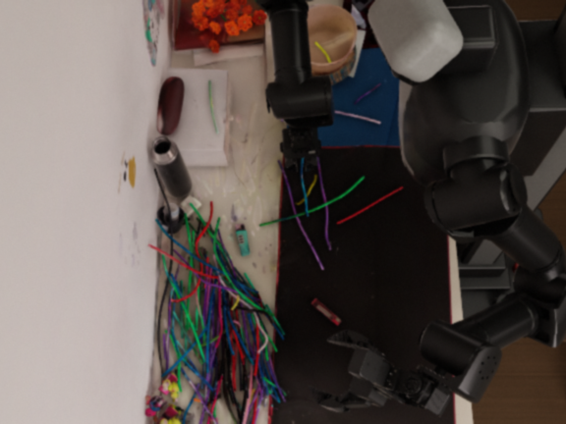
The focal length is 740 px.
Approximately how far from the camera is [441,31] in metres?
1.096

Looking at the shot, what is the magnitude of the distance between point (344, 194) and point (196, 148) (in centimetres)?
37.7

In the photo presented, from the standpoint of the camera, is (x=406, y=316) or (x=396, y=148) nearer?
(x=406, y=316)

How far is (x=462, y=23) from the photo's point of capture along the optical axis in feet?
3.786

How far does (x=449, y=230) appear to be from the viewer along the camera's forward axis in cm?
124.2

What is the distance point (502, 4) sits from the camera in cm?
126.8

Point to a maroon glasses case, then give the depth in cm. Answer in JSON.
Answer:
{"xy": [173, 110], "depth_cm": 177.8}

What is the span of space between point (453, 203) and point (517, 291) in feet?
0.967

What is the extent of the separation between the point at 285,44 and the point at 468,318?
0.623 metres

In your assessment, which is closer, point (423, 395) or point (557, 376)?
point (423, 395)

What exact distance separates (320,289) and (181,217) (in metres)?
0.379

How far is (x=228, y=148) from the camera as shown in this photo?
73.53 inches

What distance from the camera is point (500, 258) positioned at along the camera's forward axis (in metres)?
2.094

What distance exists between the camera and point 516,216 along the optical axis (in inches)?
47.80

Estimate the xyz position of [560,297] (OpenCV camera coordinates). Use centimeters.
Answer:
(49.5, 15.3, 133.8)

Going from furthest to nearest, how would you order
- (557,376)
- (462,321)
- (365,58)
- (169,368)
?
1. (557,376)
2. (365,58)
3. (169,368)
4. (462,321)

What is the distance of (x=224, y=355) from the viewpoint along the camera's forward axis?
65.07 inches

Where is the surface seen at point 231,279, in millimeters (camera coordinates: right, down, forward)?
(-120, 156, 1703)
